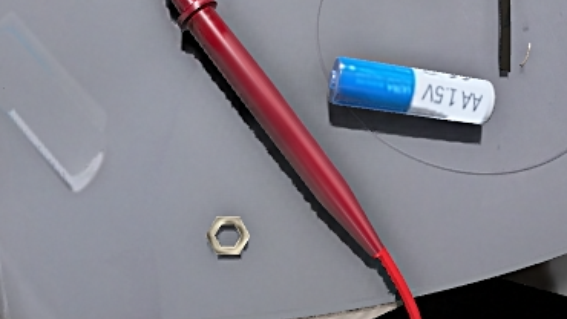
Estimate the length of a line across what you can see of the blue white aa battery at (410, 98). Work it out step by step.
Real span: about 1.3 cm
Edge pixels: (408, 115), (415, 69)
Span in the image = sqrt((415 - 408)^2 + (115 - 69)^2) = 47 px
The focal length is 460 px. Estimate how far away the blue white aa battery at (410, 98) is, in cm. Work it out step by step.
Distance = focal length * real span / span in the image = 460 * 1.3 / 47 = 12.7 cm
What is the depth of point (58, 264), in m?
0.126
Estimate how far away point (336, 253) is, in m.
0.127
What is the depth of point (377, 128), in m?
0.135
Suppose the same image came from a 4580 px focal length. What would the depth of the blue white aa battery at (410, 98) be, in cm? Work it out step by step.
Distance = focal length * real span / span in the image = 4580 * 1.3 / 47 = 126.7 cm
